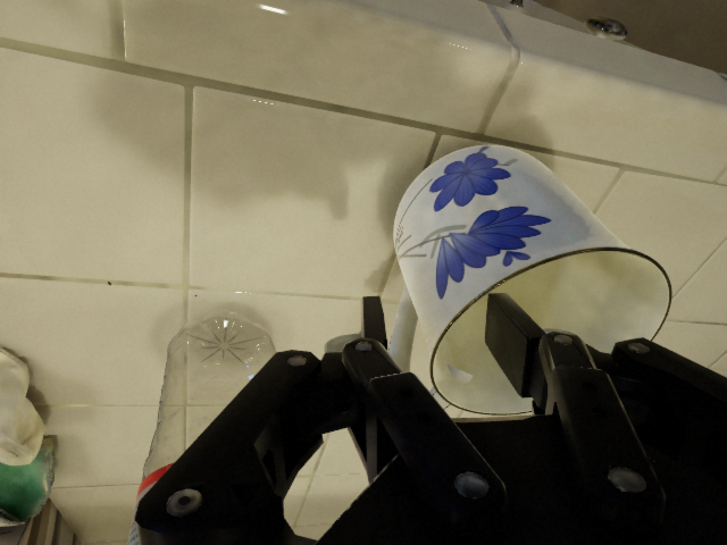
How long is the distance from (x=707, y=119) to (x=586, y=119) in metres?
0.068

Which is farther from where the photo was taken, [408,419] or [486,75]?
[486,75]

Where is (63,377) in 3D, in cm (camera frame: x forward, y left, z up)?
(27.5, 18.3, -6.4)

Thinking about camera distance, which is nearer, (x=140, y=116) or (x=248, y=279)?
(x=140, y=116)

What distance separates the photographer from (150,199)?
0.210m

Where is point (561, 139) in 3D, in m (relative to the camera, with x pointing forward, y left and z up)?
(0.227, -0.100, 0.067)

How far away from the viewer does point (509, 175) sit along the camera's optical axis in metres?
0.177

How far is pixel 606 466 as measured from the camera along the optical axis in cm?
7.7

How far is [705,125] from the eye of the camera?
234 millimetres

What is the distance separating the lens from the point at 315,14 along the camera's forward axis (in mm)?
170

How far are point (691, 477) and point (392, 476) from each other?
3.09 inches

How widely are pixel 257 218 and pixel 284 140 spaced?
1.73 inches

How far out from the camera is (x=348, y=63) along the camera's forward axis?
185 millimetres

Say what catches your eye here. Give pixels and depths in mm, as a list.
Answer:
- shiny metallic knob (613, 28): 313 mm

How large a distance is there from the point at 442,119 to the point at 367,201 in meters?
0.054

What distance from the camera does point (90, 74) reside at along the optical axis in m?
0.172

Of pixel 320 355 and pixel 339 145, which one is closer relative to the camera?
pixel 339 145

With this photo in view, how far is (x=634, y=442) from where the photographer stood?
82 mm
